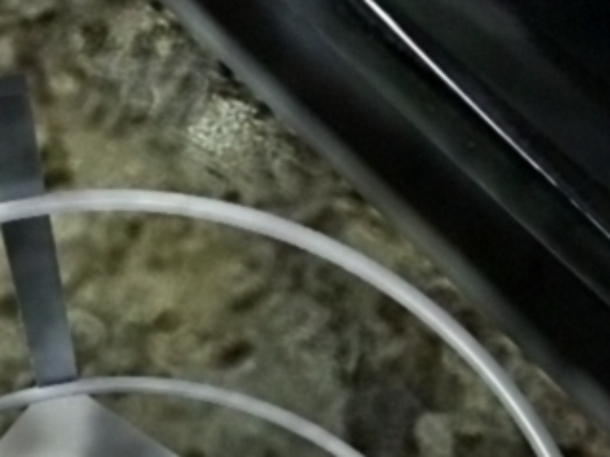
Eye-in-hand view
- Find the depth of the spot at pixel column 572, row 368. Roughly is fine.
- 29 centimeters
- Checking: how far is the spot at pixel column 436, row 270 from my camera right now? Roughly is fine.
- 32 centimeters
- Which lies at the greater depth: the spot at pixel column 83, row 10 or the spot at pixel column 568, row 283?
- the spot at pixel column 83, row 10
- What is the depth value of the spot at pixel column 413, row 129? Roughly is fine.
- 29 centimeters
- Tell me the distance from the viewpoint to the spot at pixel column 92, row 134. Roughly is fine.
- 33 centimeters
- In three-dimensional space, how far apart are the spot at pixel column 413, row 129 and the spot at pixel column 234, row 276? Roughly is fine.
- 5 centimeters
